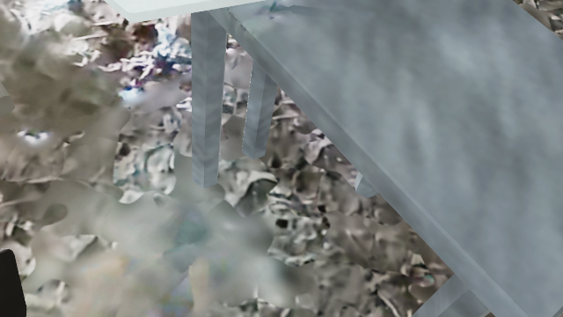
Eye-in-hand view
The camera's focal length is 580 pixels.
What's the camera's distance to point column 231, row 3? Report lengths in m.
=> 0.535 metres
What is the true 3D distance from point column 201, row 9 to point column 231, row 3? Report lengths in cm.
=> 2.8 centimetres
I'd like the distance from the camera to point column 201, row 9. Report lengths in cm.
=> 52.8 centimetres
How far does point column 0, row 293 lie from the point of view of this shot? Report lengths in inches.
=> 3.7 inches
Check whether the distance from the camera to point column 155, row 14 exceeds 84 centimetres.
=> no
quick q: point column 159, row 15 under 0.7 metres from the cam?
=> yes
